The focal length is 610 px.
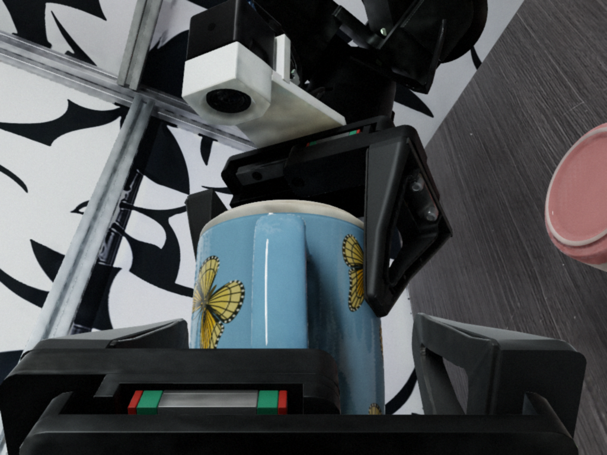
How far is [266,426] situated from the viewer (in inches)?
4.35

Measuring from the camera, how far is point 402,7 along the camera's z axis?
358mm

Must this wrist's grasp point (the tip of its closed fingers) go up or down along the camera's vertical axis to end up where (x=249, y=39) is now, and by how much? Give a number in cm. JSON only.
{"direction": "up", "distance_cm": 12.1}

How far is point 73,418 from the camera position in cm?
11.3

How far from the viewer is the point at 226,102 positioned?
0.279 metres

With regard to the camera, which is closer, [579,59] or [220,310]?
[220,310]

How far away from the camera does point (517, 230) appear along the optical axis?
625 mm

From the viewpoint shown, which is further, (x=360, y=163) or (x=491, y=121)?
(x=491, y=121)

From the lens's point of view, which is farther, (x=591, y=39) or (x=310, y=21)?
(x=591, y=39)

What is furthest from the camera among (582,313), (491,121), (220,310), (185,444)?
(491,121)

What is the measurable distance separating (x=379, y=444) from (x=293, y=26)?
0.298m

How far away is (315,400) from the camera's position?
4.63 inches

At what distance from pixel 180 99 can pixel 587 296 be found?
0.655 meters

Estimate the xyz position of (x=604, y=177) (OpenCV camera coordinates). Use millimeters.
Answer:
(172, -29, 348)

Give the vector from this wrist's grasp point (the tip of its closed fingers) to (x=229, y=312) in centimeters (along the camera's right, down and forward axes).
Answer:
(-2.9, -0.3, 3.1)

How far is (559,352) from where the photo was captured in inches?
5.32

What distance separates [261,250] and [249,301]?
0.043m

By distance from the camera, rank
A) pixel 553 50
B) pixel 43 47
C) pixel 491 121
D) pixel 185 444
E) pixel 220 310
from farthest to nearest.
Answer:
pixel 43 47
pixel 491 121
pixel 553 50
pixel 220 310
pixel 185 444

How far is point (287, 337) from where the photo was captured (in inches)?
7.58

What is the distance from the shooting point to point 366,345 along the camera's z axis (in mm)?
251

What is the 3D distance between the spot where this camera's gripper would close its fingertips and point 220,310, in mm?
48

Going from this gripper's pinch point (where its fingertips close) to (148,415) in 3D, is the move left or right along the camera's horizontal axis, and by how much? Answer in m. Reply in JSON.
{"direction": "left", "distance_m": 0.028}

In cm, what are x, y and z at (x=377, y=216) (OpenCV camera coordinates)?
(3.3, -0.5, 27.1)

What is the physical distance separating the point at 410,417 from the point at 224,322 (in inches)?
5.57

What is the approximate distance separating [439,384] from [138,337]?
9.6 centimetres

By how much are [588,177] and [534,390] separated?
260 millimetres

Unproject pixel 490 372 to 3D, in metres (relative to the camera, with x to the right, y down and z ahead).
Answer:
(0.042, 0.033, 0.139)
